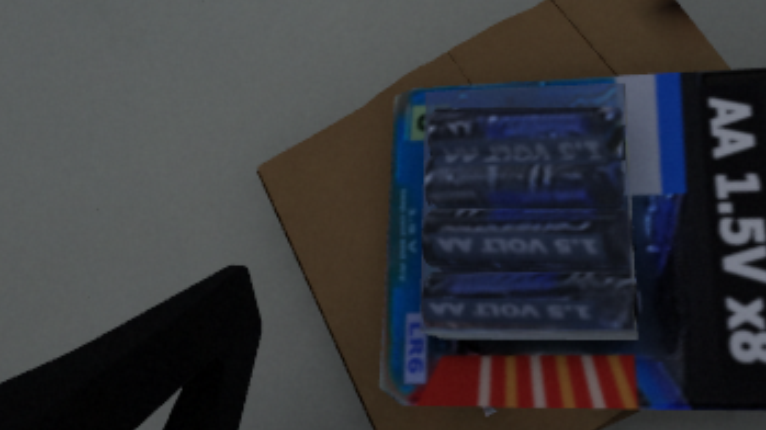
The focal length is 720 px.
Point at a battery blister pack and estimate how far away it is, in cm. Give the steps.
Location: (663, 275)
Edges: (625, 407), (630, 74)
Apparent span = sqrt((630 - 625)**2 + (407 - 74)**2) = 333 px
True span ~ 8.9 cm
Depth = focal length * true span / apparent span = 720 * 8.9 / 333 = 19.2 cm
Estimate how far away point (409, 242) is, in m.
0.201
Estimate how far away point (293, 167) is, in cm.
21.5
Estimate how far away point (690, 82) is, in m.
0.199
